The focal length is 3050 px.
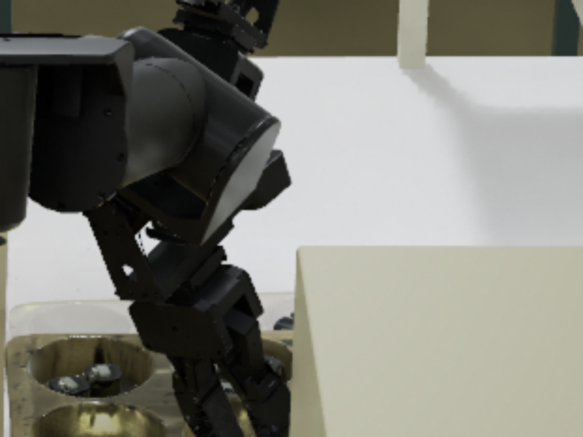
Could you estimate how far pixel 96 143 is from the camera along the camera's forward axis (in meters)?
1.936

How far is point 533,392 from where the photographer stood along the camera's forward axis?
1.607m

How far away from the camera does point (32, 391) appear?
2.447m

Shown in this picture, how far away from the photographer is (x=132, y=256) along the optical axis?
7.135ft

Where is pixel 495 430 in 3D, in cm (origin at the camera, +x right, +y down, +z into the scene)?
(10.5, 10.9, 156.9)

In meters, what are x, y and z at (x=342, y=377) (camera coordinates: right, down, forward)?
(0.027, 0.085, 1.616)

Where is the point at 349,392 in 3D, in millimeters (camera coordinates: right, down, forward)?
(31, 92, 1601)

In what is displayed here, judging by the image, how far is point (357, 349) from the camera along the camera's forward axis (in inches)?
64.78

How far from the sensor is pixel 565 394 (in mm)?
1606

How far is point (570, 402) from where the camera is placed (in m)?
1.599

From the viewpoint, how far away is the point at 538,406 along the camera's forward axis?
159.4 centimetres

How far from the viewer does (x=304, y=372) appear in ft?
5.568
